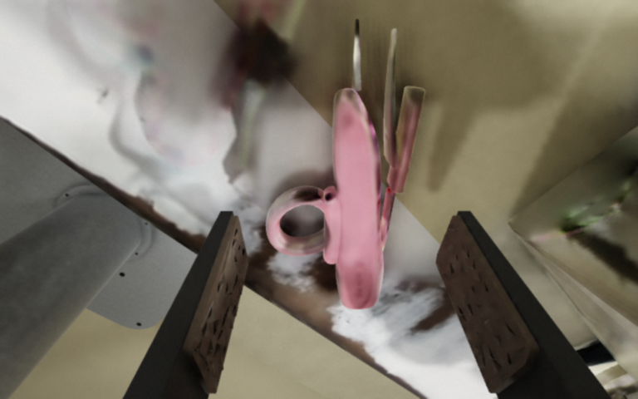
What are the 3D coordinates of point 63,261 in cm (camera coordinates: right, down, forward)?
(-38.8, 9.4, 43.5)

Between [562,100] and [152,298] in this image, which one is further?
[152,298]

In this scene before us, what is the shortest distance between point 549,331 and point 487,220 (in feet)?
0.267

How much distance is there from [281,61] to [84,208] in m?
0.603

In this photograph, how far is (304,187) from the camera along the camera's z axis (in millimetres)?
119

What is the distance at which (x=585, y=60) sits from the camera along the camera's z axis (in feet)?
0.350

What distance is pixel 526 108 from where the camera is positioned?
0.114 m

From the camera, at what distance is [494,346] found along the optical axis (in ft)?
0.242

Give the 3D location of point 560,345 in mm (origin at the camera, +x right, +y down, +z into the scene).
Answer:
(51, 31, 61)

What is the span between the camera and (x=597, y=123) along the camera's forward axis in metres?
0.118

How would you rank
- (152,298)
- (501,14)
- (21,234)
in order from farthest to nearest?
(152,298) → (21,234) → (501,14)

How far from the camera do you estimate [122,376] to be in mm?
1318

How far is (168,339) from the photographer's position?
62mm

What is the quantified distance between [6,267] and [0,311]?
68mm

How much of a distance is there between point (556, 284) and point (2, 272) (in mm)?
591

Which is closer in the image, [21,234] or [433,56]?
[433,56]

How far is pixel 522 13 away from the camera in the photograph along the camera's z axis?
0.324 ft
